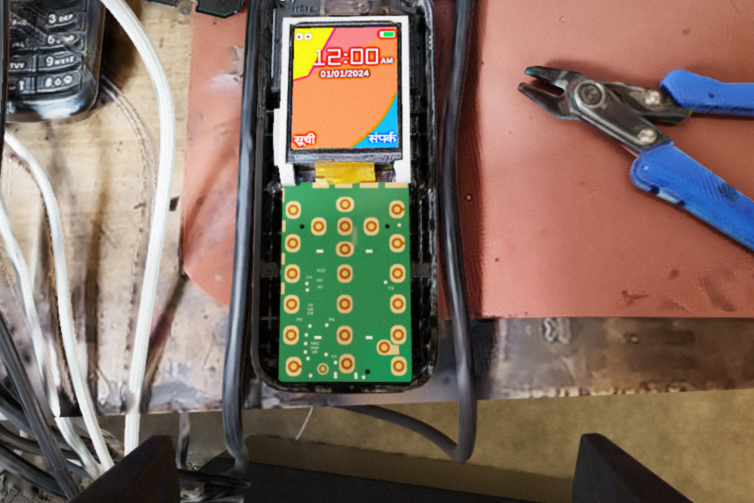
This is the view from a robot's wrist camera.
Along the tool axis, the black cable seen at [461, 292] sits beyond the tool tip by 76 mm.
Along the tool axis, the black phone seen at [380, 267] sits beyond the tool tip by 74 mm.
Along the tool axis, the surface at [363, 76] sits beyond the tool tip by 103 mm.
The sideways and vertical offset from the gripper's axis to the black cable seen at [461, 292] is 24 mm right and 14 mm down.
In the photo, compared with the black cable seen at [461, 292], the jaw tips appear lower.
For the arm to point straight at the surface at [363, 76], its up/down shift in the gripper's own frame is 38 mm up.
